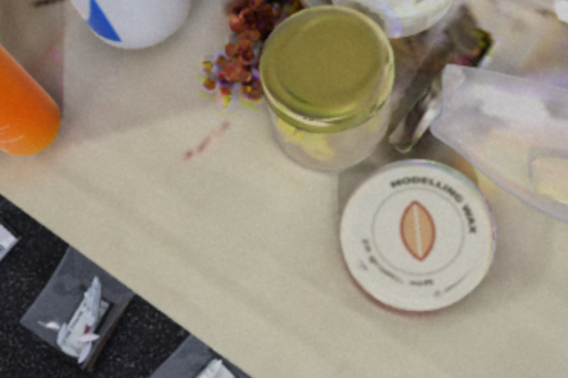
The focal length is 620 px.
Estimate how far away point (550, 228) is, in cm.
22.4
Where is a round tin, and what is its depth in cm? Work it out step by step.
Position in the image: (441, 241)
Edges: (340, 234), (497, 234)
Span in pixels = 497 - 340 = 157 px
Real span: about 5.2 cm
Distance = focal length * real span / span in pixels = 620 * 5.2 / 157 = 20.5 cm
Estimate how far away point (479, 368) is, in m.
0.212
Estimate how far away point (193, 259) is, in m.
0.234
